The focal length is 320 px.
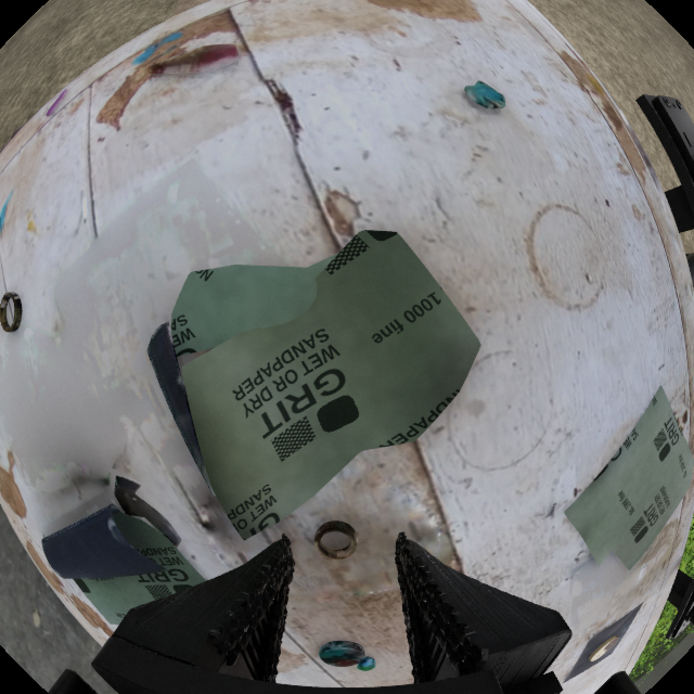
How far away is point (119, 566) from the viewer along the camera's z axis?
0.365ft

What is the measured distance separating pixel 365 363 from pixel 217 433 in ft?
0.204

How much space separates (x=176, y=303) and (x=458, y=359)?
4.64 inches

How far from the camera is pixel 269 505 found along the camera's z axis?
4.64 inches

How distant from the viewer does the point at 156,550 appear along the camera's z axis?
12.6 centimetres

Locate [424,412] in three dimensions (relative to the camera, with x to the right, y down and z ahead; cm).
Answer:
(3.0, 2.6, 12.0)

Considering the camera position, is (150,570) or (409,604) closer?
(409,604)

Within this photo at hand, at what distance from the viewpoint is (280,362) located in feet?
0.389

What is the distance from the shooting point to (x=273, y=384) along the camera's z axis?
116 mm

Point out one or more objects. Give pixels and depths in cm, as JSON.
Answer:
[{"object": "smaller dark ring", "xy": [336, 525], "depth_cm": 12.3}, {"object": "flat green sandpaper sheet", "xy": [639, 487], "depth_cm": 13.1}, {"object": "rough turquoise stone", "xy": [489, 101], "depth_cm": 11.4}, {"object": "curled green sandpaper", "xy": [294, 412], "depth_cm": 11.8}, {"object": "dark multicolour oval stone", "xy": [350, 651], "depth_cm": 12.7}, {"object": "folded green sandpaper", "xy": [127, 579], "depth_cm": 12.7}]

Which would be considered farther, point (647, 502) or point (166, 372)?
point (647, 502)

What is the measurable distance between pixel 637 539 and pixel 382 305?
0.264 meters

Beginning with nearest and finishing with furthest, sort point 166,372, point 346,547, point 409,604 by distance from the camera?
1. point 409,604
2. point 166,372
3. point 346,547

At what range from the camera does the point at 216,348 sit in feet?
0.382

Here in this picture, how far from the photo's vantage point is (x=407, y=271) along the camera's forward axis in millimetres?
116

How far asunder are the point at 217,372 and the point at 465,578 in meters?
0.108

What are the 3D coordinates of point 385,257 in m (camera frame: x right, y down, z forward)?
(0.015, -0.034, 0.116)

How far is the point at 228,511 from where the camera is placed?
10.9 centimetres
